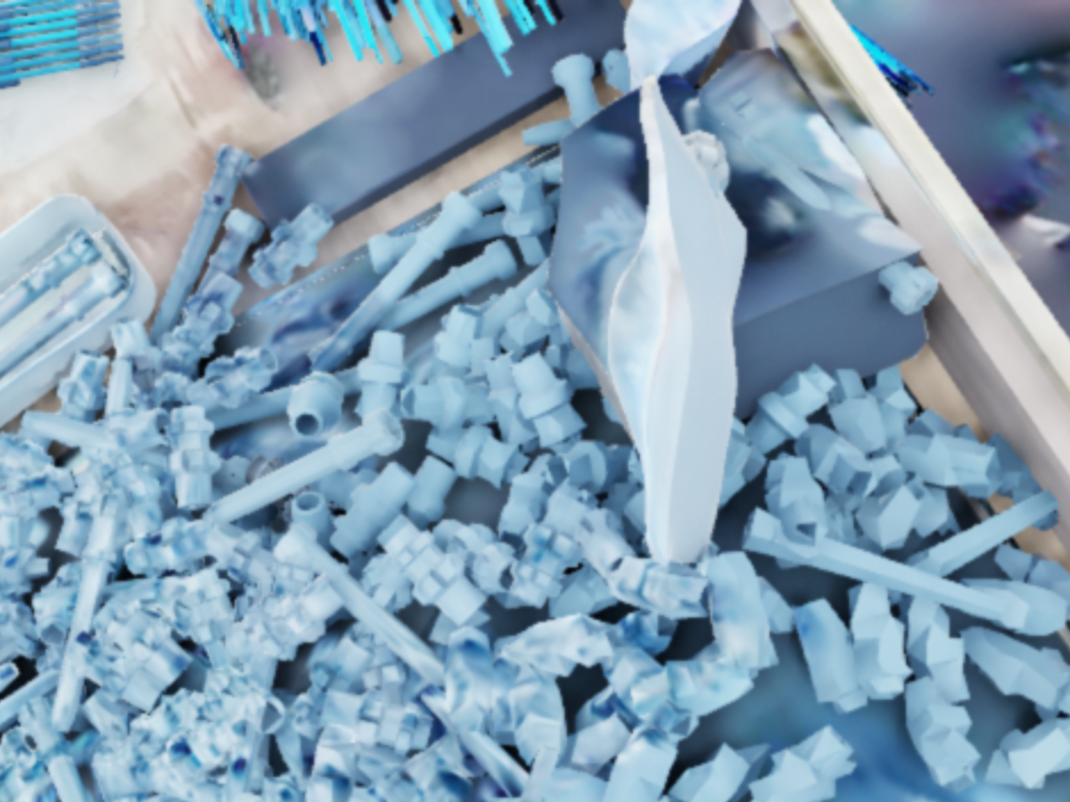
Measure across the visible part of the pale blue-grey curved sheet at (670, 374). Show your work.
True size ~ 15.3 cm
Edges: (658, 562), (687, 143)
Apparent size = sqrt((687 - 658)**2 + (562 - 143)**2) = 420 px
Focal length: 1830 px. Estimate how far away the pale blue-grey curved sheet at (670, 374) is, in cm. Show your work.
Distance from the camera = focal length * true size / apparent size = 1830 * 15.3 / 420 = 66.7 cm
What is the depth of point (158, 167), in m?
0.87
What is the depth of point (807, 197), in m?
0.72
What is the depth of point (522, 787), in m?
0.68
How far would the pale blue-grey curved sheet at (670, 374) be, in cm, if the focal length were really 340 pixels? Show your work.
Distance from the camera = focal length * true size / apparent size = 340 * 15.3 / 420 = 12.4 cm
